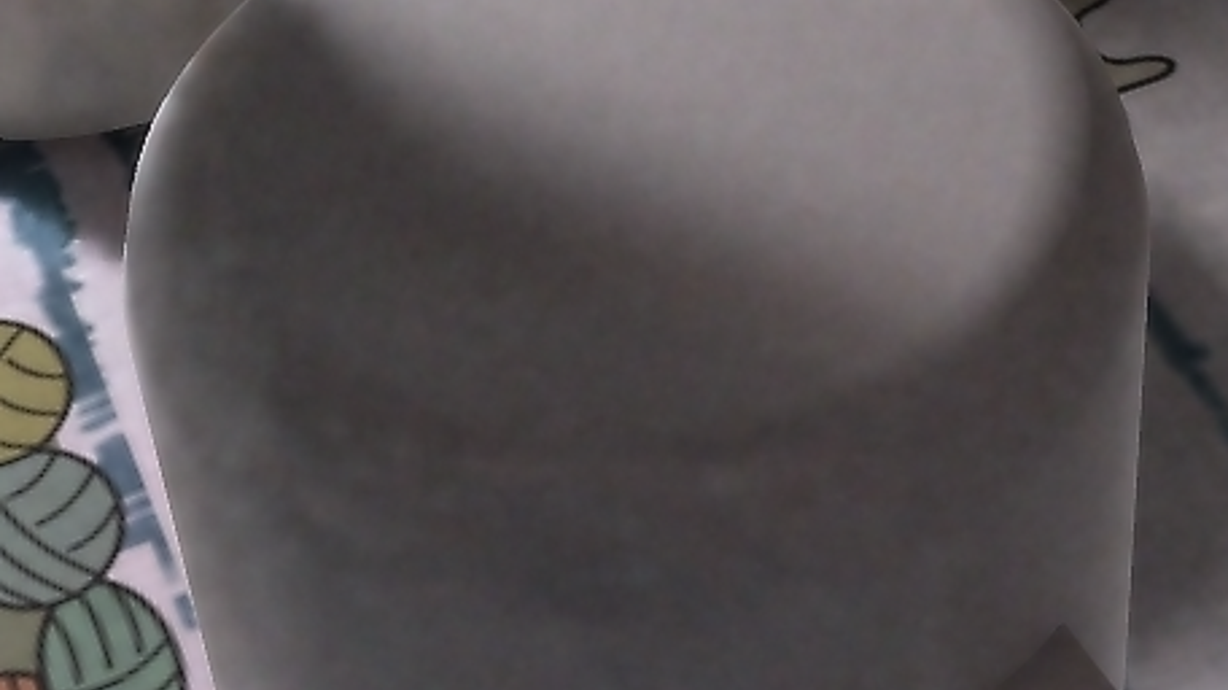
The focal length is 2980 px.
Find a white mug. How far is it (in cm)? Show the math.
Pixel: (674, 270)
Edge pixels: (186, 574), (1144, 365)
Apparent size = √((1144 - 186)² + (574 - 365)²) = 981 px
True size ≈ 7.1 cm
Distance = focal length × true size / apparent size = 2980 × 7.1 / 981 = 21.6 cm
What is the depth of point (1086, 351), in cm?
20.8
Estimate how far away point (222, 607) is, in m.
0.219
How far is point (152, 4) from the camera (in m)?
0.370
